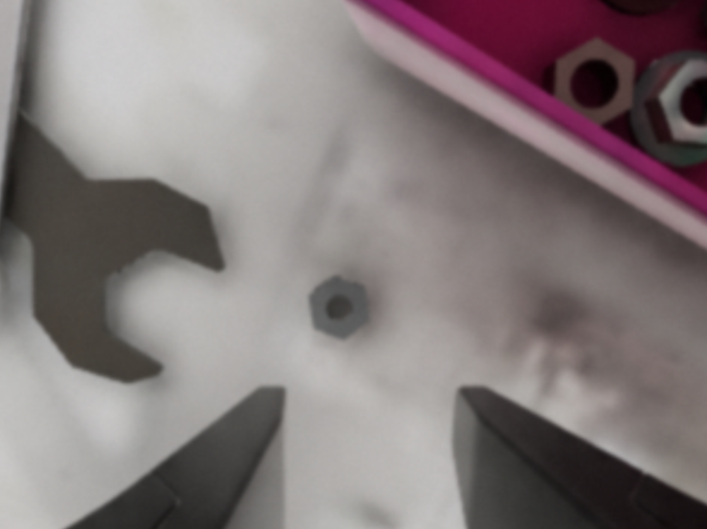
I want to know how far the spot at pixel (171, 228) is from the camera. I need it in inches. roughly 6.0 inches
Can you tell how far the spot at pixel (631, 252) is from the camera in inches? roughly 6.5 inches
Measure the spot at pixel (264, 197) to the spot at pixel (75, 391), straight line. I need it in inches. roughly 2.3 inches
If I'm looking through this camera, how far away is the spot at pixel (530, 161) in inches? roughly 6.4 inches
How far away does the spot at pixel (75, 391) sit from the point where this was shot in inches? roughly 6.2 inches
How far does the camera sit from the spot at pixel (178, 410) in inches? roughly 6.3 inches
